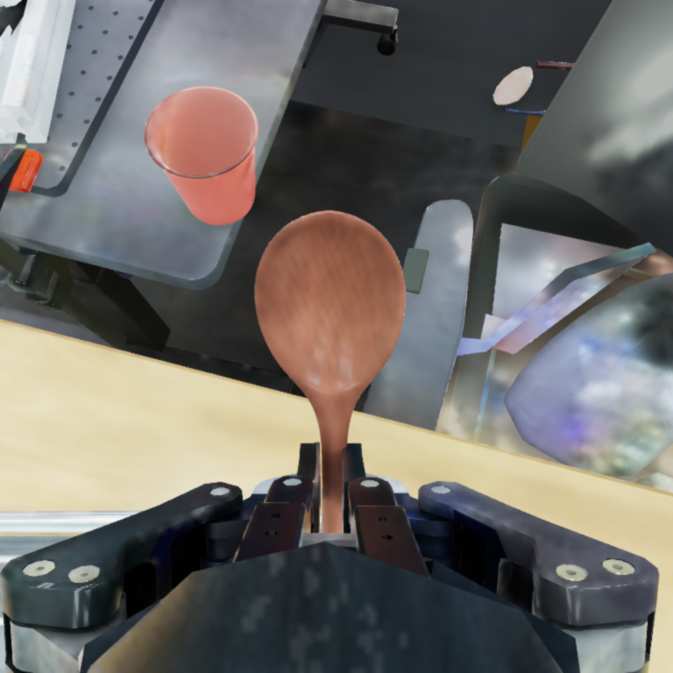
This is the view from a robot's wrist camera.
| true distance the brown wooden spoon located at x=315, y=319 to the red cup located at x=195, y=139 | 13.3 in |
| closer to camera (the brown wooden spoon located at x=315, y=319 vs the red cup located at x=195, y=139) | The brown wooden spoon |
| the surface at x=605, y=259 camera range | 23.9 in |
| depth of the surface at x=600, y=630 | 4.3 in |
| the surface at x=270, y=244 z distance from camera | 6.2 in |
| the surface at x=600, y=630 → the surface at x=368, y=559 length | 2.6 in |
